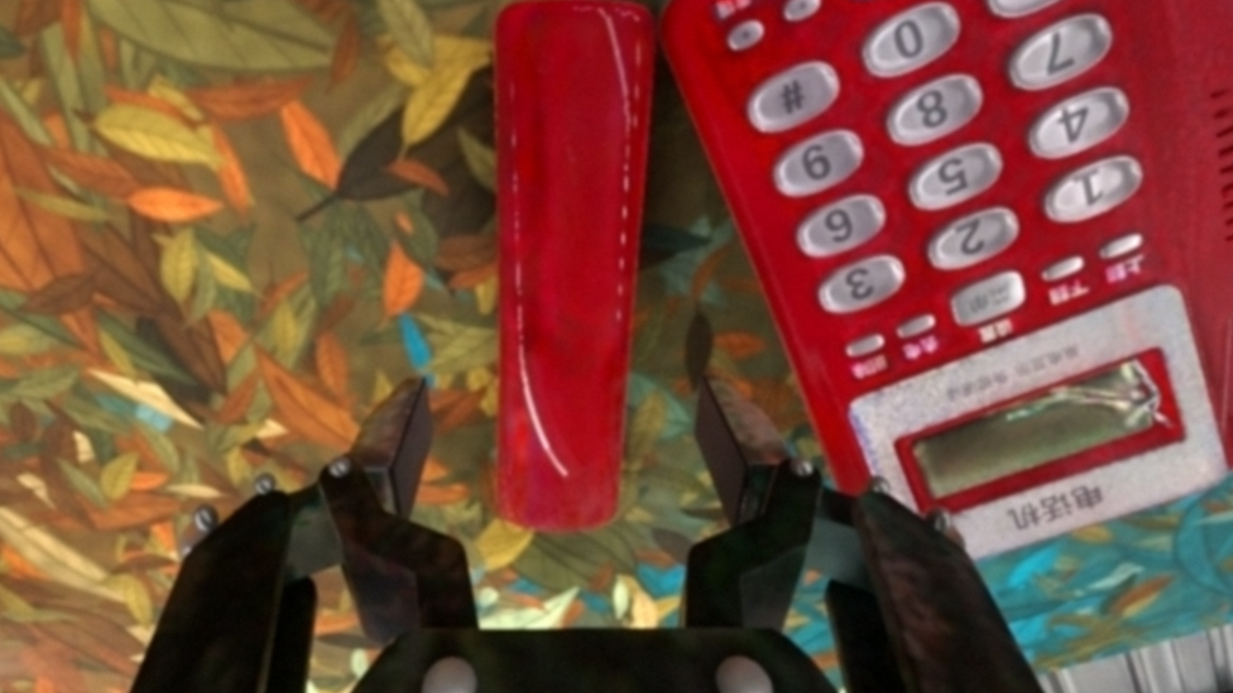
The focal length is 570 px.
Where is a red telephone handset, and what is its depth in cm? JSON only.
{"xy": [563, 354], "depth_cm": 17.9}
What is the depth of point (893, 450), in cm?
17.6
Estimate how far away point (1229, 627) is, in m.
0.30
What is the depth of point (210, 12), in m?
0.17
